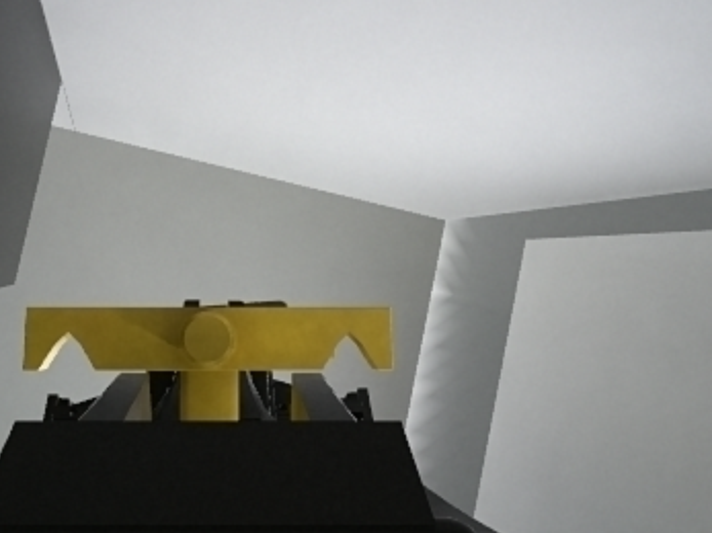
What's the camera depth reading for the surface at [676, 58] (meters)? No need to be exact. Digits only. 1.3
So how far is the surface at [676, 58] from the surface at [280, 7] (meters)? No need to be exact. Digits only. 0.8
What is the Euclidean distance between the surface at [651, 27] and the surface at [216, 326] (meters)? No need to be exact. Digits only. 1.3
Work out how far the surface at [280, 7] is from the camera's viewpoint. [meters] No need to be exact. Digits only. 1.3
